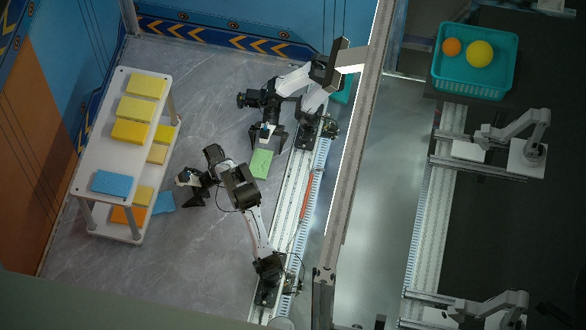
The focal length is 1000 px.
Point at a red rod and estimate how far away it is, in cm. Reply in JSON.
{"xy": [302, 210], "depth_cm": 346.8}
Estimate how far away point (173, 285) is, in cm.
335.9
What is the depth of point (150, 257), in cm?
340.6
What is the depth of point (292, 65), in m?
3.791
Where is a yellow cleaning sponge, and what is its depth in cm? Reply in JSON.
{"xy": [119, 130], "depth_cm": 321.1}
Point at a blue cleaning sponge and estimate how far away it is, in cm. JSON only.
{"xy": [120, 186], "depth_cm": 313.2}
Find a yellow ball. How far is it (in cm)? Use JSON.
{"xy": [480, 54], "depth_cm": 362.9}
